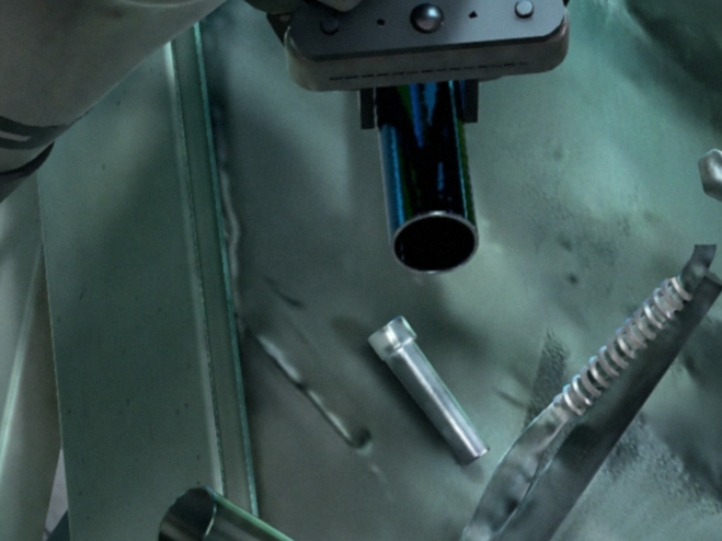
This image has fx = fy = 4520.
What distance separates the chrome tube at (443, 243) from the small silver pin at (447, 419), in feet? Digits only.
0.3
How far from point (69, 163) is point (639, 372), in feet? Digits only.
1.2
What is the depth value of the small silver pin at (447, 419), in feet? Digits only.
7.0
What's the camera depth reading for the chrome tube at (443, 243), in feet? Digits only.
6.9
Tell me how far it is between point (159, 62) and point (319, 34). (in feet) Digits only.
0.7
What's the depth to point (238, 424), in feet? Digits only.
6.6
